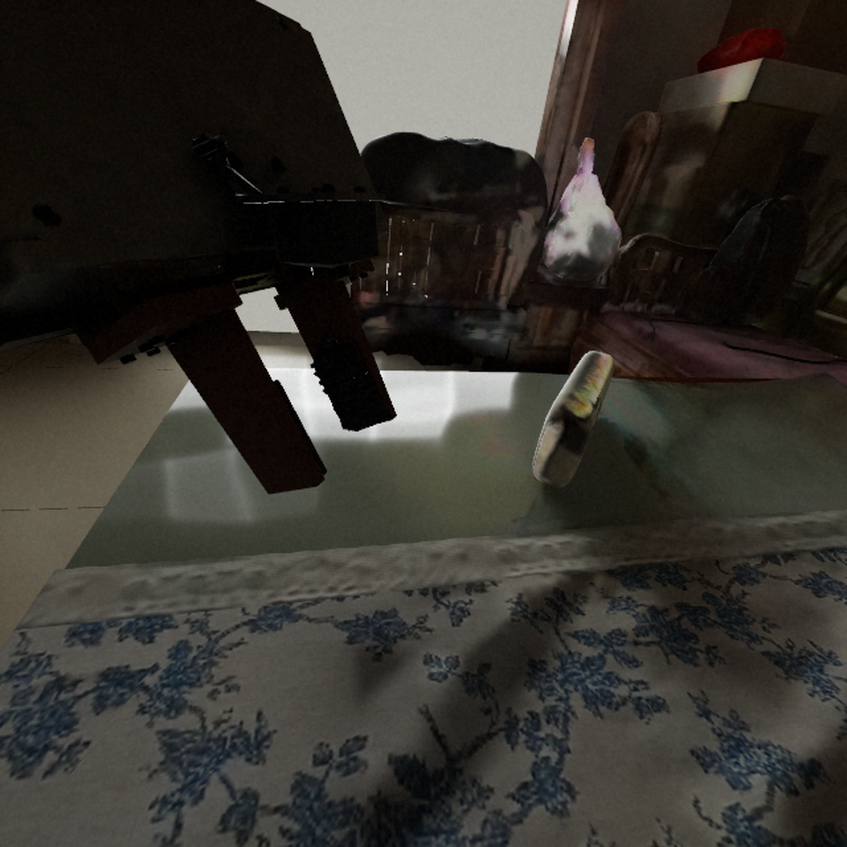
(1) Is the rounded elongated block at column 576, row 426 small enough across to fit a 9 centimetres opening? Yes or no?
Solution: yes
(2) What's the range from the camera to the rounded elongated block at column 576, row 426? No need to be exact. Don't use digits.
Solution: thirty-two centimetres
